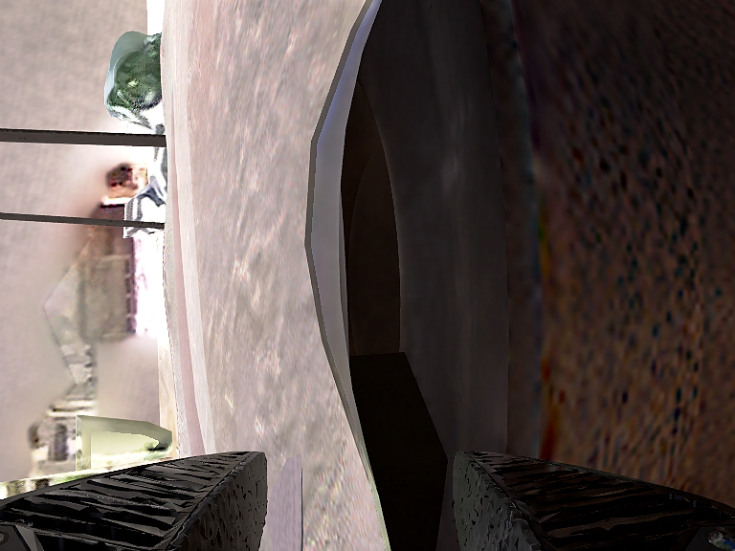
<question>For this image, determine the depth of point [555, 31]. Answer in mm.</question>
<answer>192</answer>
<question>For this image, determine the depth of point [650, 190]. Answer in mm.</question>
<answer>203</answer>
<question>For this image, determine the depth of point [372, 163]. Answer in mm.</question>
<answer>412</answer>
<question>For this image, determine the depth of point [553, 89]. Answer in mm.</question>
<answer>185</answer>
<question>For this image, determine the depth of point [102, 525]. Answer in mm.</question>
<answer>91</answer>
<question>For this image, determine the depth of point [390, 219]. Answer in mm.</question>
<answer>402</answer>
